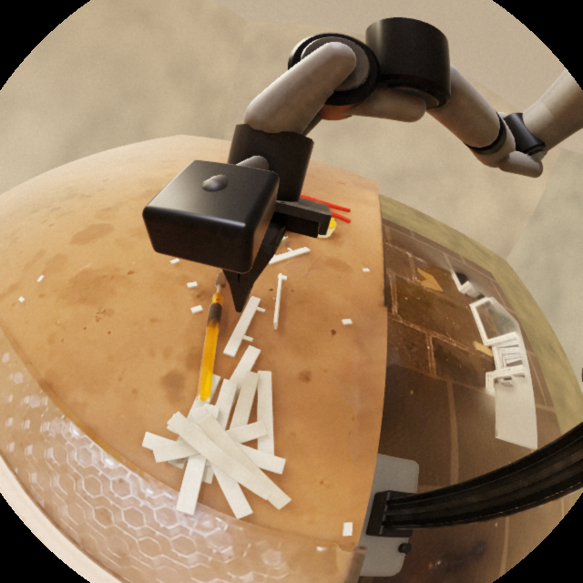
Camera-to-point [159, 532] range?
Approx. 88 mm.
What's the range from the camera to the strip at [255, 480]?
Approx. 133 mm.
Depth reading at point [75, 449]?
Approx. 106 mm.
What depth does the camera see point [261, 475] at?
Approx. 136 mm.
Could you work out the distance between the strip at [255, 480] and point [75, 449]?
Approx. 145 mm.
What's the distance from my viewpoint to point [199, 216]?
Approx. 69 mm.
Need to know the nearer one: point [209, 355] or point [271, 140].
Point [271, 140].
Camera-to-point [48, 387] range?
Approx. 129 mm.
